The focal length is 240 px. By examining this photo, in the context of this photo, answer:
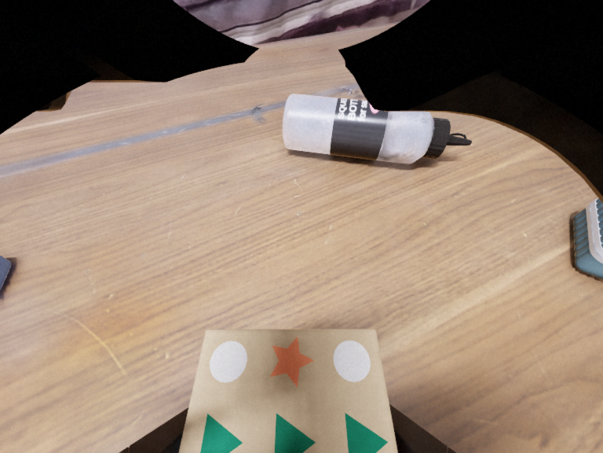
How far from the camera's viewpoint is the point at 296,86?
1.394ft

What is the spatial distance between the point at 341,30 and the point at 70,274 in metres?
0.744

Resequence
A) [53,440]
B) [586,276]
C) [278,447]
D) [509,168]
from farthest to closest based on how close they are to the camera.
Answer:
1. [509,168]
2. [586,276]
3. [53,440]
4. [278,447]

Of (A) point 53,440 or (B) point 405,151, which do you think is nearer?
(A) point 53,440

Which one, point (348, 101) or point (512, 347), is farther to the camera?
point (348, 101)

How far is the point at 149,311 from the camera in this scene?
191 mm

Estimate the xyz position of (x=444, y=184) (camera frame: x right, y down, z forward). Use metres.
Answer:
(0.162, -0.048, 0.277)

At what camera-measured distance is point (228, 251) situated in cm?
22.4

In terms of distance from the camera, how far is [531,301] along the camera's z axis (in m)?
0.196

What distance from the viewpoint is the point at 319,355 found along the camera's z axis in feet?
0.247

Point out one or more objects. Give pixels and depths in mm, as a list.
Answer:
- clear grey bottle (336, 121): 259 mm

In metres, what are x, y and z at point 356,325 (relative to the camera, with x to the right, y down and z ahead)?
(0.041, 0.075, 0.185)

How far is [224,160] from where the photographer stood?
303 mm

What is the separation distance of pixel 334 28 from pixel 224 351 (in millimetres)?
766

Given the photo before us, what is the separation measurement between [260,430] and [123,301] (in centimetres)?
18.6

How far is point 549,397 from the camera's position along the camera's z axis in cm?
15.8

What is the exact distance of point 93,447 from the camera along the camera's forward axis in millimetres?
143
